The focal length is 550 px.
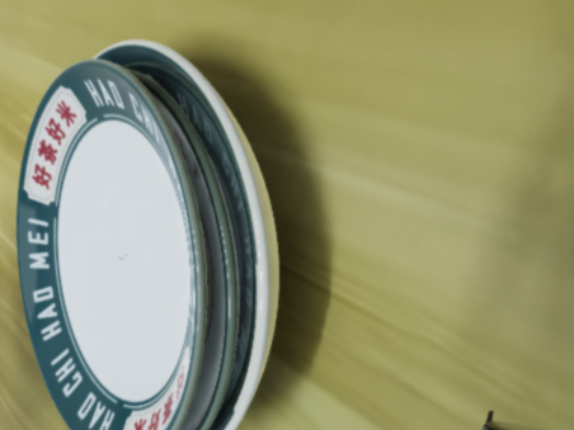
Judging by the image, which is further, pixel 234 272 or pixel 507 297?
pixel 234 272

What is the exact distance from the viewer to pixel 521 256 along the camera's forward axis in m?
0.173

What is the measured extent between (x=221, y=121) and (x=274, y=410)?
146mm

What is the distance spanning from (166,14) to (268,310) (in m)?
0.193

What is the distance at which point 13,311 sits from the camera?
0.539 m

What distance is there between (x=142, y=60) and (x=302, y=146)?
88 mm

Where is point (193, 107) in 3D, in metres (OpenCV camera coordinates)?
(-0.040, -0.047, 0.245)

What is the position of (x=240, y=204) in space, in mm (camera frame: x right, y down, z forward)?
(-19, -4, 229)

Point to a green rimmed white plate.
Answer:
[127, 317]

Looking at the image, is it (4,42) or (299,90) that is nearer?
(299,90)

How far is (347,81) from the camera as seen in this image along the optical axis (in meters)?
0.223

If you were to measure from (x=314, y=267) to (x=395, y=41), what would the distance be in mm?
101

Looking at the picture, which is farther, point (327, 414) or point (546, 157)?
point (327, 414)

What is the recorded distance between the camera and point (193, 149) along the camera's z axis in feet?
0.704

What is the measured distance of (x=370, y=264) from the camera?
220mm

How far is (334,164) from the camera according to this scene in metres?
0.231

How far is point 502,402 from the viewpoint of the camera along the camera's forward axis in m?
0.181

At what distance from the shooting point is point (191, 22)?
0.300 meters
